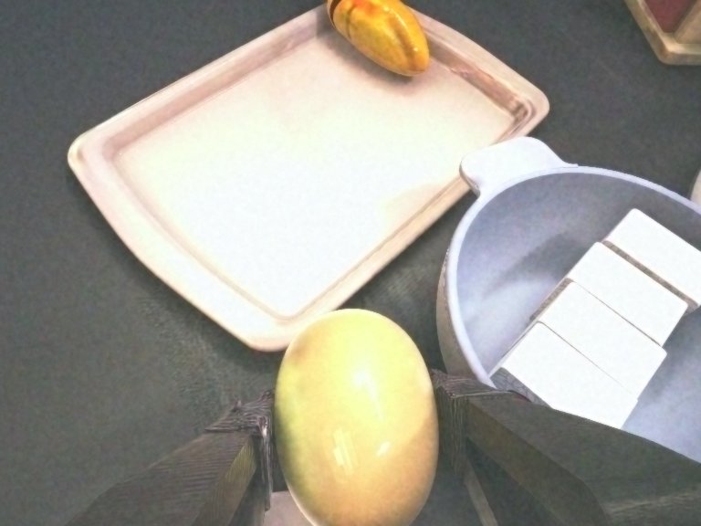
1. how far the white block located at (x=630, y=289) from the smooth oval food located at (x=376, y=402)
Roughly is fine.
4 in
2. I want to know how far the white block located at (x=630, y=289) is from the camera. Roughly is fine.
7 in
3. From the camera, how far is the smooth oval food located at (x=376, y=402)? Roughly is fine.
4 in
4. How far does the camera sit from the point at (x=488, y=89)? Roughly is fine.
11 in
5. i need the depth for the point at (x=538, y=214)
Roughly is fine.
8 in
